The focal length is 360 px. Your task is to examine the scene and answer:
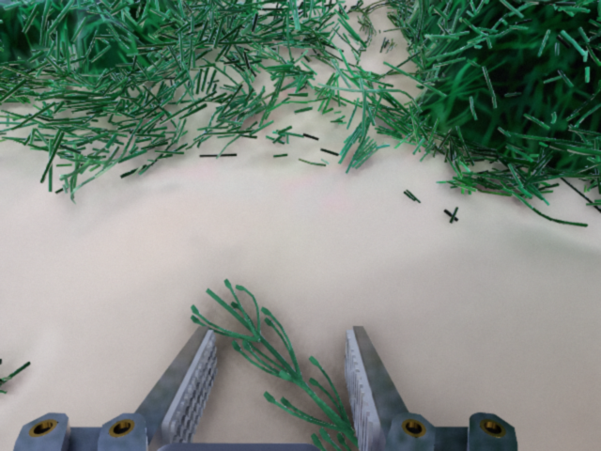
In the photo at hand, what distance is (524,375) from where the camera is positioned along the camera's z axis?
161mm

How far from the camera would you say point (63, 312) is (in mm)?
176

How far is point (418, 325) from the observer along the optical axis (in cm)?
17.3

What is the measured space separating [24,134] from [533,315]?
0.327m

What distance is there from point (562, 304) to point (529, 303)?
0.66 inches

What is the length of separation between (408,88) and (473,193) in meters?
0.103

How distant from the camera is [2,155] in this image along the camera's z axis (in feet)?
0.763

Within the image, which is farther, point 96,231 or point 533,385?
point 96,231

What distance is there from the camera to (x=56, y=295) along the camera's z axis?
18.0cm

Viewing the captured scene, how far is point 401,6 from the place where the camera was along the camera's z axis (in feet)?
1.108

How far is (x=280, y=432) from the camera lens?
0.148 metres

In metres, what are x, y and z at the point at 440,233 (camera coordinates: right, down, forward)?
(0.079, 0.004, 0.202)

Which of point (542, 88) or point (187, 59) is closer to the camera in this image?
point (542, 88)

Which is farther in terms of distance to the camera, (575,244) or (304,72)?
(304,72)

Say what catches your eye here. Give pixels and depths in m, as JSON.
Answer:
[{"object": "green plant stem", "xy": [346, 427], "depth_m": 0.139}]

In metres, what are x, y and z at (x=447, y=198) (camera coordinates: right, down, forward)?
(0.088, -0.016, 0.216)

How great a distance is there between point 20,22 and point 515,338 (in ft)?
1.265

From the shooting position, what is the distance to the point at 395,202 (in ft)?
0.701
